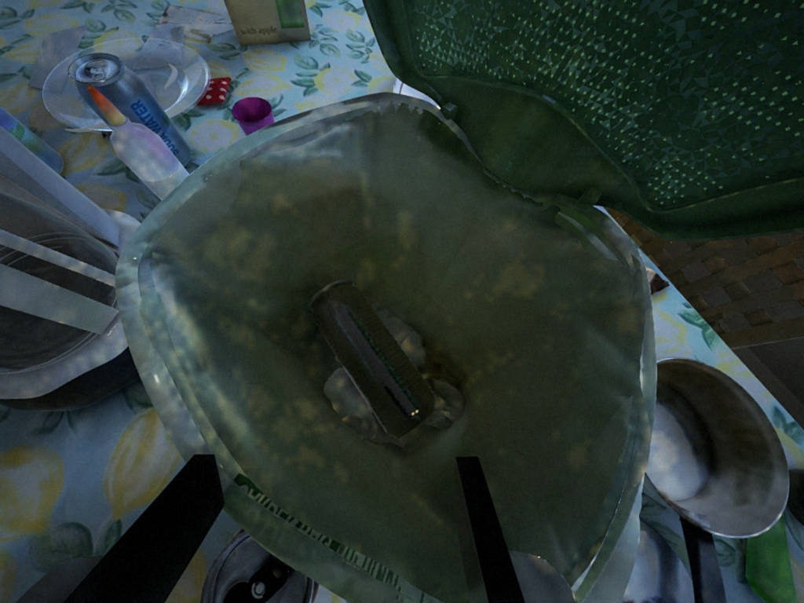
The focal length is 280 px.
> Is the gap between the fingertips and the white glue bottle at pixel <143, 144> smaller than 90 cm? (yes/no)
yes
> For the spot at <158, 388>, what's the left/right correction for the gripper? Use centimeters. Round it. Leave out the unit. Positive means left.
9
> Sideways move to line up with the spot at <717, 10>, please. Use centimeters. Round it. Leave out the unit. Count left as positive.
-13
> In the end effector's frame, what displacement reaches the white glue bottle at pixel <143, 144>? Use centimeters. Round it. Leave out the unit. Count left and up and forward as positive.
27, 16, 27
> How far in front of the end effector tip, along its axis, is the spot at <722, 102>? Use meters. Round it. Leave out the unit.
0.04
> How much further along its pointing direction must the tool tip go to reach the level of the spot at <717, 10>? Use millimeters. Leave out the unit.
34
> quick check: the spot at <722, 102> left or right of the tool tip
right
